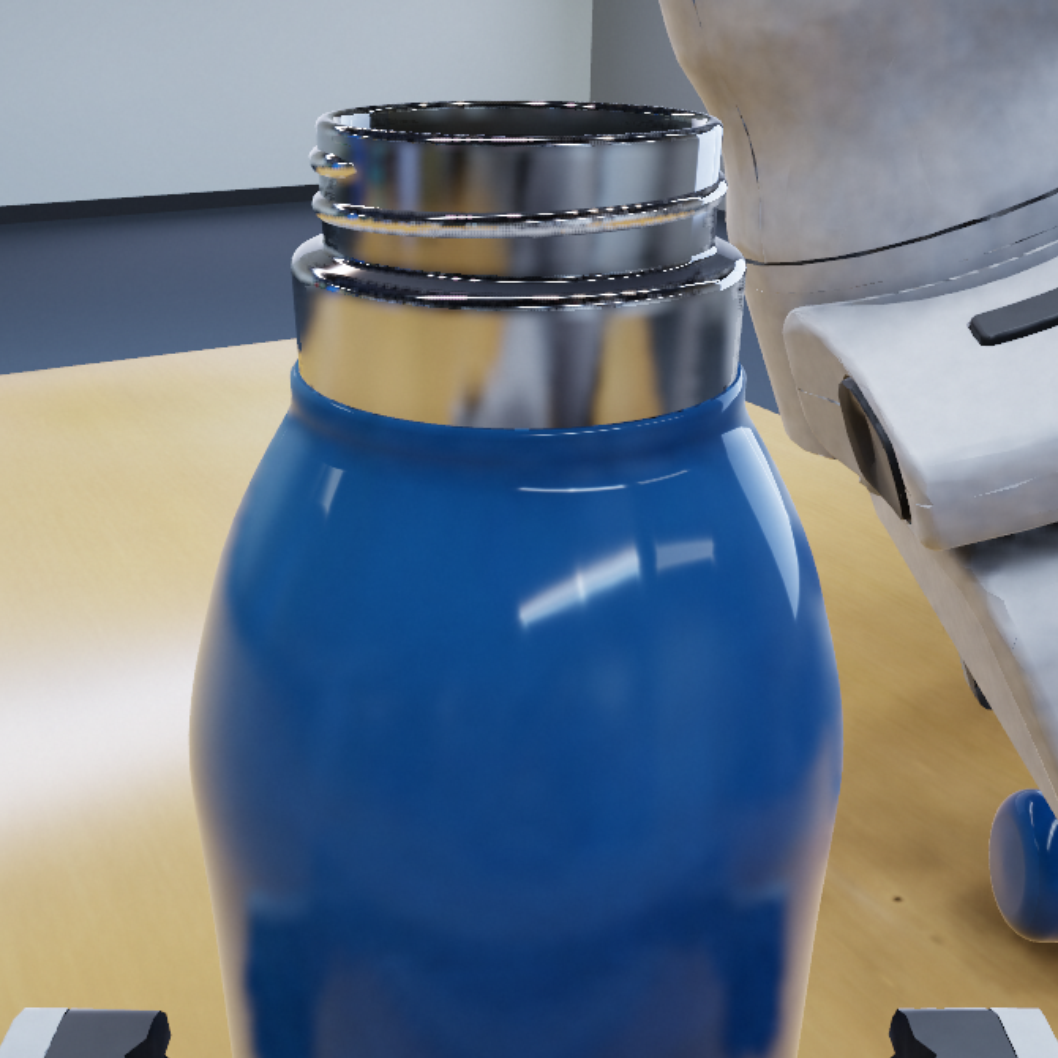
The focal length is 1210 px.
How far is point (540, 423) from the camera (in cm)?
9.3
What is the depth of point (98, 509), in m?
0.640
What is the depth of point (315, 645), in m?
0.098
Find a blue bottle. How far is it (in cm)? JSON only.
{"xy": [578, 839], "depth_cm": 9.6}
